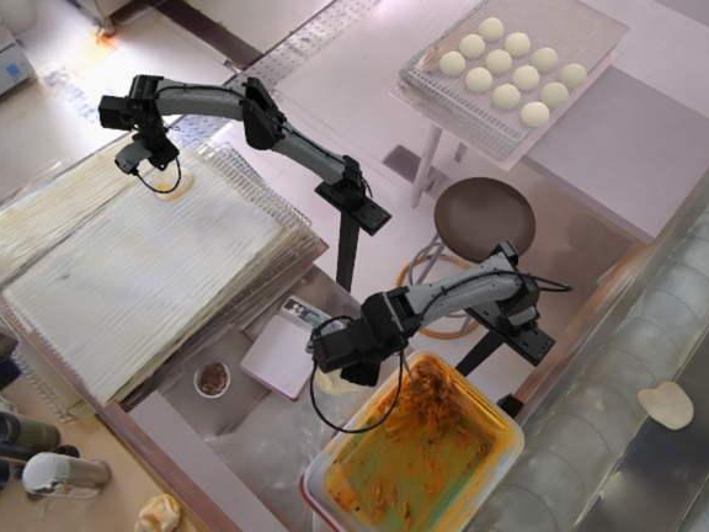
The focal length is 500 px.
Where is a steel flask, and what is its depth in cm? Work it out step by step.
Location: (67, 479)
Edge pixels: (62, 496), (67, 455)
Apparent span = √((67 - 62)² + (496 - 455)²) = 41 px
Physical span ≈ 6.9 cm
Depth = focal length × physical span / apparent span = 500 × 6.9 / 41 = 84.1 cm
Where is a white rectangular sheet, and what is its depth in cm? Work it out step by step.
Location: (188, 257)
Edge pixels: (51, 350), (231, 187)
Apparent span = √((231 - 51)² + (350 - 187)²) = 243 px
Physical span ≈ 55.9 cm
Depth = focal length × physical span / apparent span = 500 × 55.9 / 243 = 115.0 cm
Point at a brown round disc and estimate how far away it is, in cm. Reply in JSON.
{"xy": [463, 217], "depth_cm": 146.7}
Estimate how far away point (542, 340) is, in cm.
116.5
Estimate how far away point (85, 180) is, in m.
1.473
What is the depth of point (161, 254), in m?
1.191
